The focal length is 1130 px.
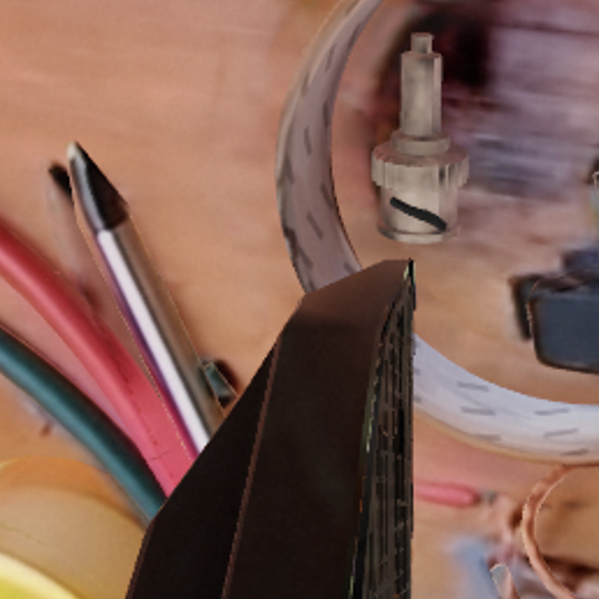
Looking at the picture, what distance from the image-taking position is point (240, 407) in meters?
0.09

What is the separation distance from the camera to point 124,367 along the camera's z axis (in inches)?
8.17

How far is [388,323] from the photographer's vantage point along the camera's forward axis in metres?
0.09

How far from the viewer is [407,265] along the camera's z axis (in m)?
0.11

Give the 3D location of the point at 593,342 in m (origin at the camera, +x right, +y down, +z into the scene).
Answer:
(0.044, 0.006, 0.167)

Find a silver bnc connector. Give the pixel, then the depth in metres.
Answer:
[423,214], 0.167 metres

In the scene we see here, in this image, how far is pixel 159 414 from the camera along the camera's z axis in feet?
0.69

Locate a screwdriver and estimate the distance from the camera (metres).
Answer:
(186,398), 0.197 metres

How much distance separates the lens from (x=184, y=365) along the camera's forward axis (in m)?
0.20

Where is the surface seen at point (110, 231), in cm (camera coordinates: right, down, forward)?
(-3.0, -1.1, 18.9)

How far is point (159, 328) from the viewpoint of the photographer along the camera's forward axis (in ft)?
0.64

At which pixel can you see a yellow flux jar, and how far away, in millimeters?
[26,521], 208 millimeters

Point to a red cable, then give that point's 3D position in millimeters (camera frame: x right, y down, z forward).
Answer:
[138,412], at (-28, 20, 208)

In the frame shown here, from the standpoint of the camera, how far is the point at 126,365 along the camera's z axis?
8.19 inches

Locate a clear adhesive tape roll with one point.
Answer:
(307,210)
